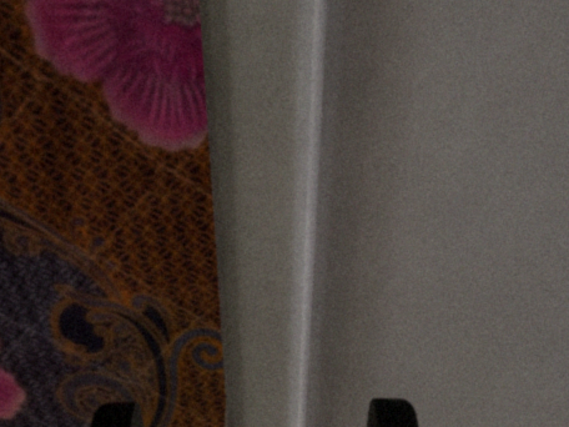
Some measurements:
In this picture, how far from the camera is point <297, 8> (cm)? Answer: 9.5 centimeters
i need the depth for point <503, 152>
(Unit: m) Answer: 0.122 meters
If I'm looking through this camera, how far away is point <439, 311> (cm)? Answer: 14.7 centimeters
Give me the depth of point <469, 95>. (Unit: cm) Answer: 11.5 centimeters
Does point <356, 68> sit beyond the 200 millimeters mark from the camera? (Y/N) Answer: N
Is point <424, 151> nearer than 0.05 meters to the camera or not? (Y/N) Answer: N
